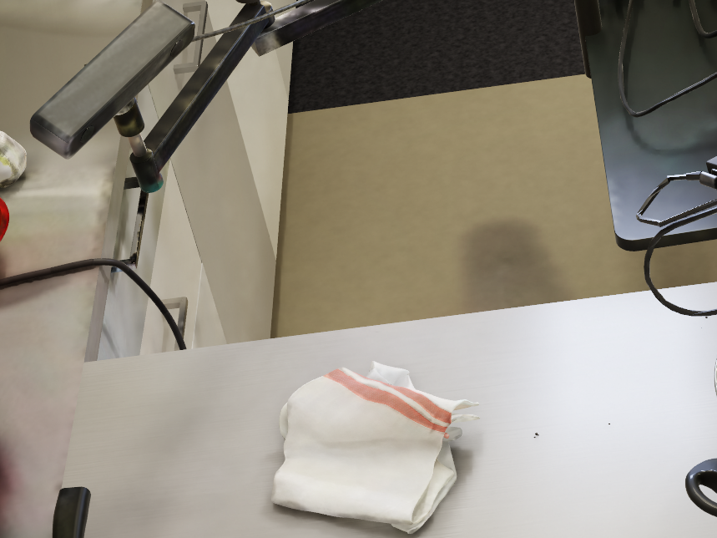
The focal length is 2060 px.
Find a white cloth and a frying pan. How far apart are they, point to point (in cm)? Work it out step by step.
White cloth: at (362, 441), depth ≈ 191.8 cm
Frying pan: at (66, 511), depth ≈ 182.2 cm
Difference across the image ≈ 26.1 cm
Depth difference = 191.8 − 182.2 = 9.6 cm
Total distance = √(difference across the image² + depth difference²) = √(26.1² + 9.6²) = 27.8 cm
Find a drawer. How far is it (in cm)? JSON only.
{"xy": [181, 284], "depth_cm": 271.5}
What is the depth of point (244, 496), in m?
1.921
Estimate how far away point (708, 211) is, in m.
1.609
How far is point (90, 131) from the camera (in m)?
1.741
